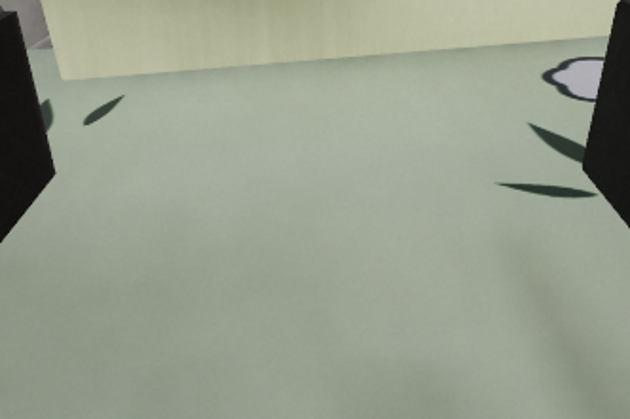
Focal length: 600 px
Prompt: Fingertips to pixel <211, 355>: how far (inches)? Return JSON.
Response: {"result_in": 3.9}

